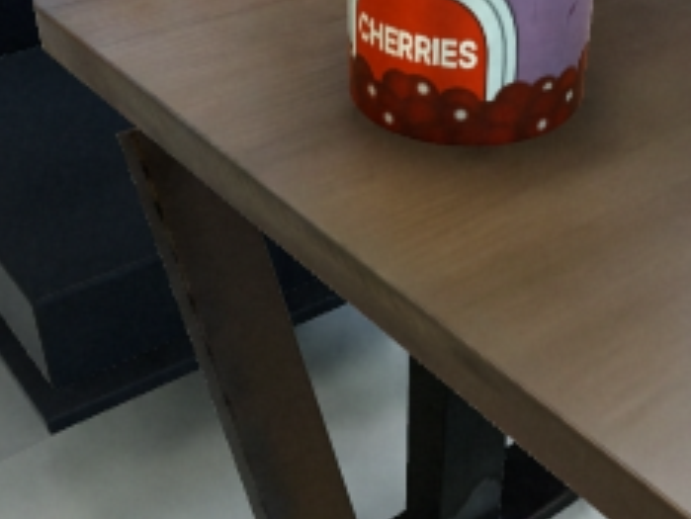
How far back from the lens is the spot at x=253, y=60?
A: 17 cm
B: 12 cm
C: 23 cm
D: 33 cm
D
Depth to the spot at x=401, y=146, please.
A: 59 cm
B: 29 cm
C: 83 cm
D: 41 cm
B
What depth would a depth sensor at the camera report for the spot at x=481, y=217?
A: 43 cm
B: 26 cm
B
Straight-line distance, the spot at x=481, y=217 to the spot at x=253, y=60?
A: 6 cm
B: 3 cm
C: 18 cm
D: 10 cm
D
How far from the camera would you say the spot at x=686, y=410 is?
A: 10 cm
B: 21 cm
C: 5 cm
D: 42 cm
B
